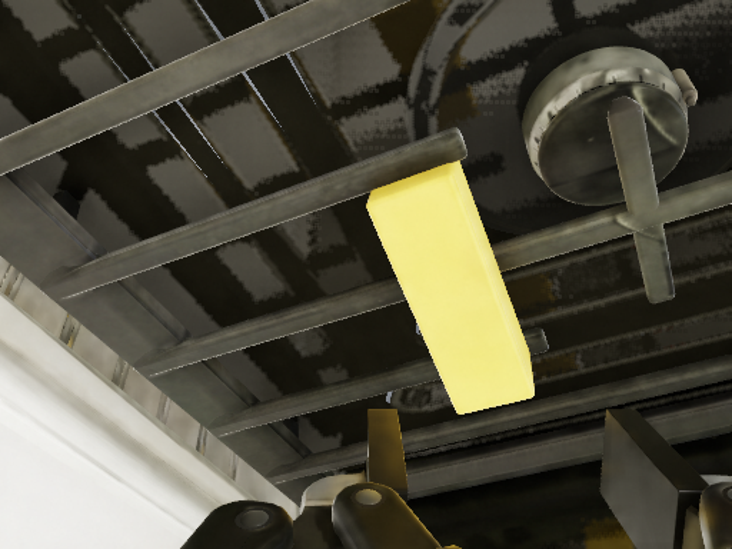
Relative to the camera, pixel x=676, y=431 sits at a depth of 31.9 centimeters.
The distance from the camera to the yellow block at x=459, y=335 comes out to 21.8 centimeters.
Of the stove grate at x=289, y=463 and pixel x=582, y=29, the one with the larger depth is the stove grate at x=289, y=463.
As for pixel x=272, y=391 and pixel x=512, y=385, the farther away is pixel x=272, y=391.
In camera coordinates, pixel x=501, y=3 has a depth of 22.7 centimeters.
From where the picture was taken, pixel x=133, y=302 is about 25.3 centimeters away.
The distance from the stove grate at x=289, y=463 to pixel x=582, y=29 is 23.1 centimeters.
Measured from the camera, pixel x=655, y=162 is 24.8 centimeters away.
